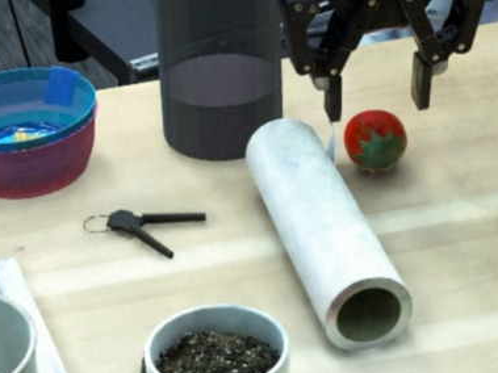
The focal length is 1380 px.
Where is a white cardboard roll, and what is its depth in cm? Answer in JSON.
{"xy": [340, 265], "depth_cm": 81.6}
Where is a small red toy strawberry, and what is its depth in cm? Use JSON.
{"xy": [373, 147], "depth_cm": 97.2}
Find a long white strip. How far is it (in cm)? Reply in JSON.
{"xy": [7, 280], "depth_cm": 90.8}
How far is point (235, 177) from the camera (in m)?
1.011
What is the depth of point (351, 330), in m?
0.833
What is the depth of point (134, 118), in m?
1.103
